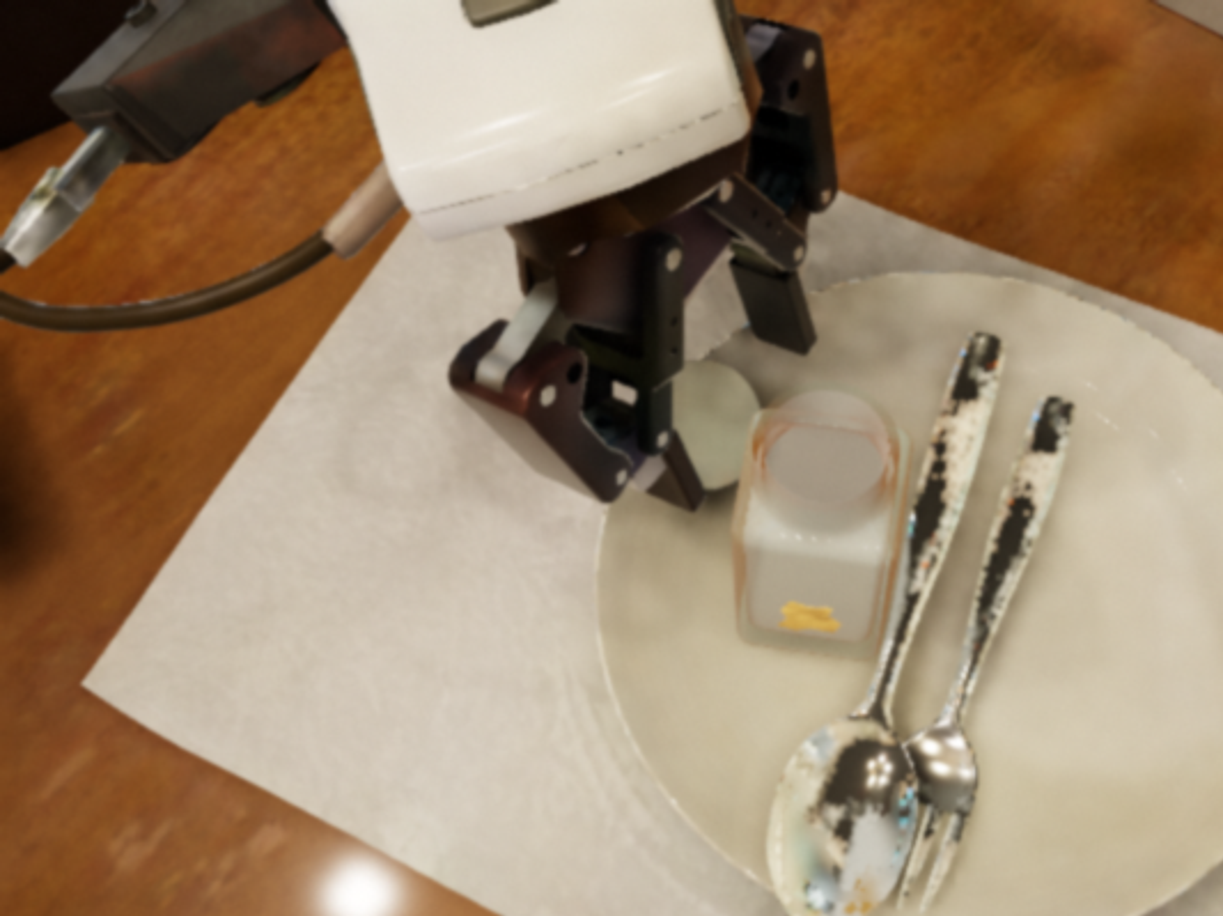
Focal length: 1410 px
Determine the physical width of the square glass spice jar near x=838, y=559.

44 millimetres

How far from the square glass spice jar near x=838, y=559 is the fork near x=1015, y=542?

99 millimetres

